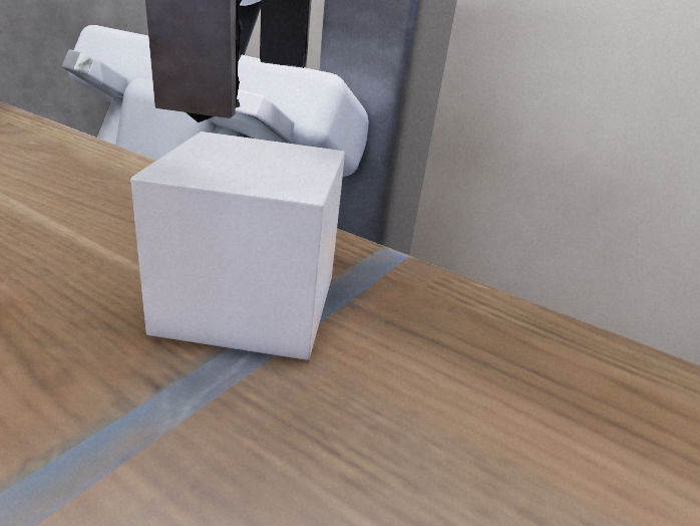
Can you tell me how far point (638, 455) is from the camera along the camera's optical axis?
0.173 meters

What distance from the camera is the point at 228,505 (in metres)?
0.140

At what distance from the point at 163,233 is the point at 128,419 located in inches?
2.45

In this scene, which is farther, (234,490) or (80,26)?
(80,26)

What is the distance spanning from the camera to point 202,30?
12.0 cm

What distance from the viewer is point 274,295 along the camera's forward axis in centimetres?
18.4

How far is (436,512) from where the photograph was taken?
14.5 cm

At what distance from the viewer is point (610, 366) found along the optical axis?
216 mm

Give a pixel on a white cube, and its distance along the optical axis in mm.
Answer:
(273, 260), 177 mm

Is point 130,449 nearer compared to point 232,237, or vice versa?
point 130,449

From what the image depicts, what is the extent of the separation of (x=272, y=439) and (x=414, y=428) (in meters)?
0.048

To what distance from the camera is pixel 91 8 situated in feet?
4.376

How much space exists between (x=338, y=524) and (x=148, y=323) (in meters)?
0.105

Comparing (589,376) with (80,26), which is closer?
(589,376)

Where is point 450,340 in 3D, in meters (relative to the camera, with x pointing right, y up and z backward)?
(0.043, -0.033, -0.220)

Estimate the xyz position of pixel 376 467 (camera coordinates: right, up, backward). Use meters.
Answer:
(0.008, -0.063, -0.157)

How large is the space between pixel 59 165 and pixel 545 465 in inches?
13.74

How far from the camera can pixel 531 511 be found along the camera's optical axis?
5.87 inches
